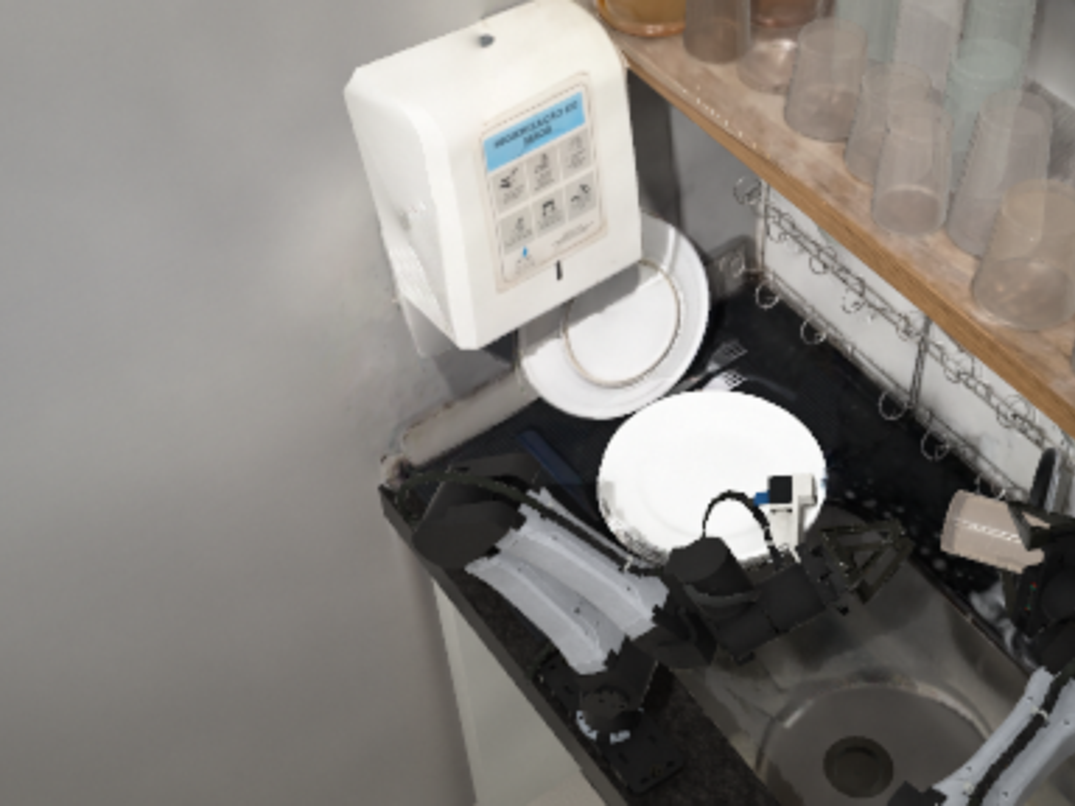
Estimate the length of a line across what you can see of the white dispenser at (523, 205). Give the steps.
Actual span ~ 33.2 cm
Edge pixels: (460, 31), (559, 304)
Span in the image = sqrt((559 - 460)**2 + (304 - 31)**2) = 290 px
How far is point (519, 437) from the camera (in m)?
2.105
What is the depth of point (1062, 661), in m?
1.319
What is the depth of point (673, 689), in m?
1.840
